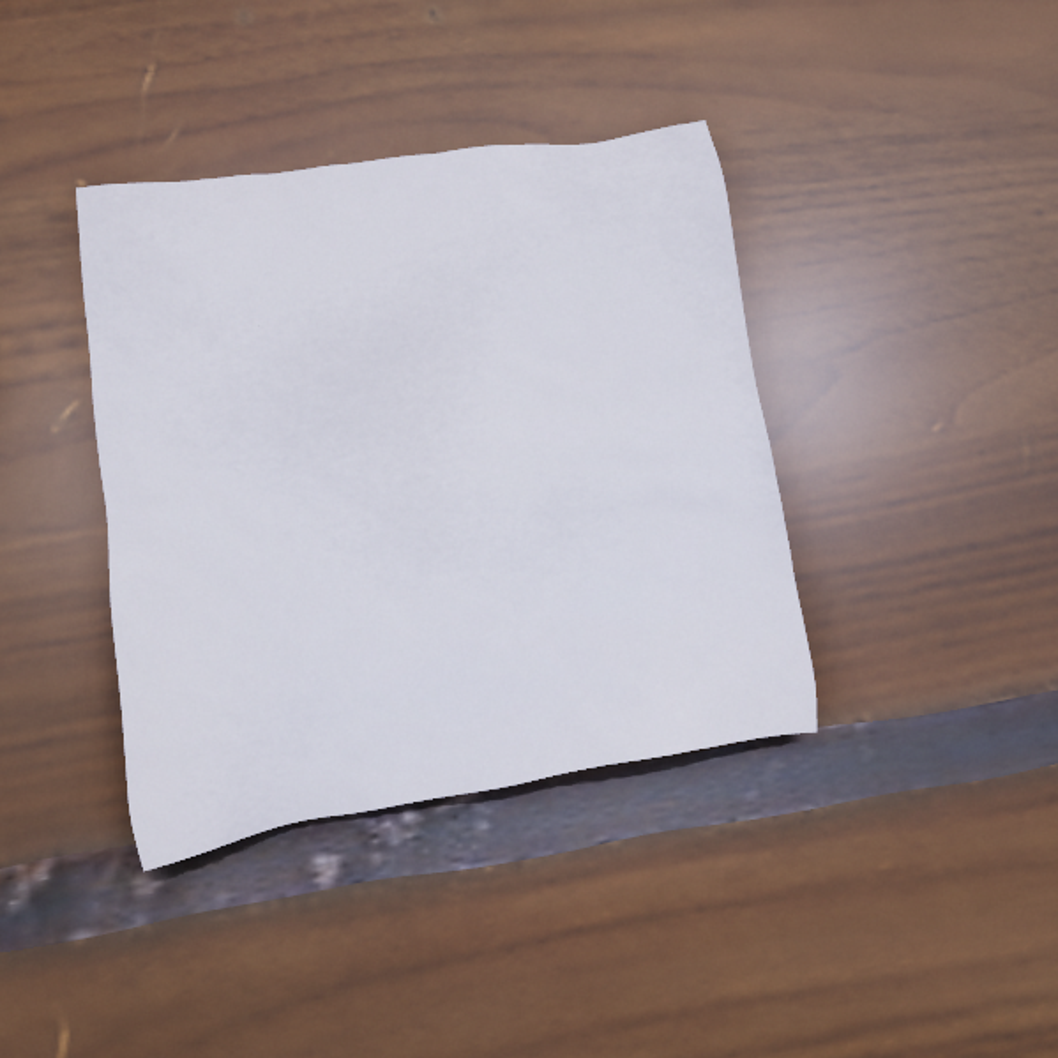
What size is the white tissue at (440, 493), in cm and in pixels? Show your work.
Actual span ≈ 14.9 cm
Endpoints: (108, 529), (771, 458)
Span in pixels = √((771 − 108)² + (529 − 458)²) = 667 px
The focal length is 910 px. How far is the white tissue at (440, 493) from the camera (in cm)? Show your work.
Depth = focal length × actual span / span in pixels = 910 × 14.9 / 667 = 20.3 cm
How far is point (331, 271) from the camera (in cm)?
21.3
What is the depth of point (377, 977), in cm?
19.5
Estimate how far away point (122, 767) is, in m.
0.197
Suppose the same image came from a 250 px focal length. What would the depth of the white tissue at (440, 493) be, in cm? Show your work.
Depth = focal length × actual span / span in pixels = 250 × 14.9 / 667 = 5.6 cm
